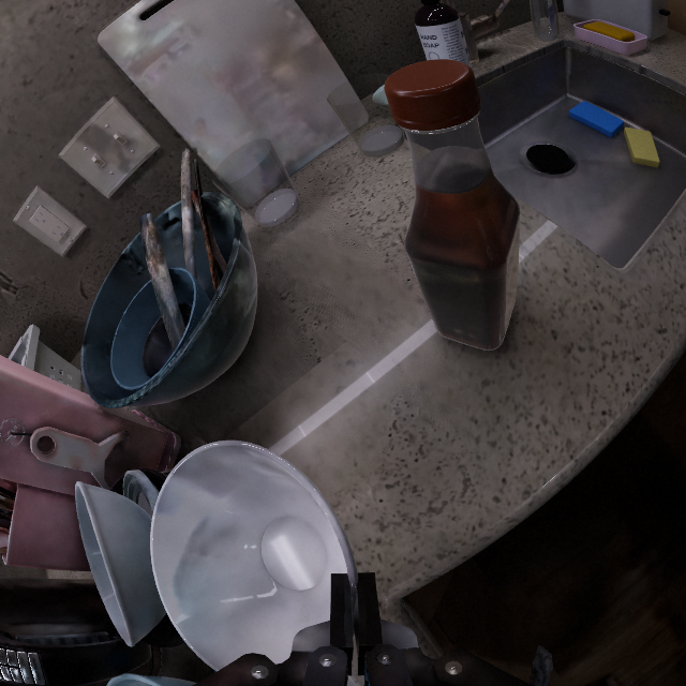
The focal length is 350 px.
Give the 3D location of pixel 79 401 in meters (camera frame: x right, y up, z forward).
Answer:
(-0.252, -0.056, 0.266)

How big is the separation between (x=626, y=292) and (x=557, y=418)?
0.450ft

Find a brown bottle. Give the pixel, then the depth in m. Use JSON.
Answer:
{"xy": [451, 180], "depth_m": 0.144}

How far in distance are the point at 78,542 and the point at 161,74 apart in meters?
0.58

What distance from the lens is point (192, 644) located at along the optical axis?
123 mm

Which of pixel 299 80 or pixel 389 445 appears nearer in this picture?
pixel 389 445

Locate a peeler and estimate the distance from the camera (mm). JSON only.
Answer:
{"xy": [90, 453], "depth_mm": 264}

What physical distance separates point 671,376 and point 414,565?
3.947 feet

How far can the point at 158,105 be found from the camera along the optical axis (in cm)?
35.1

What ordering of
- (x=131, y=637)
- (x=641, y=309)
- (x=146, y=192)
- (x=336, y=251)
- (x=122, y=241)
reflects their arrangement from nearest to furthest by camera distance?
(x=131, y=637) < (x=641, y=309) < (x=336, y=251) < (x=146, y=192) < (x=122, y=241)

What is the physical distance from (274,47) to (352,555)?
0.56 meters

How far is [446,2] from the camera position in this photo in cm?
37.7

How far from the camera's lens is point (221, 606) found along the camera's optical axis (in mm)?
153

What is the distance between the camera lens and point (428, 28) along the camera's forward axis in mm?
377

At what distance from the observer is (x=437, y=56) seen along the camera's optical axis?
0.42 meters

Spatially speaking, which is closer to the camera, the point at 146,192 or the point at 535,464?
the point at 535,464

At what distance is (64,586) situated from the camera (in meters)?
0.23

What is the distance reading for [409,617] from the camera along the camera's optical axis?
21.2 centimetres

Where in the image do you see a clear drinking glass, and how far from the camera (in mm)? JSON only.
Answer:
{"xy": [253, 165], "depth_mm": 437}

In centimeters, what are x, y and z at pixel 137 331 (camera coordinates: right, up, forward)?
(-25.2, 1.4, 37.9)
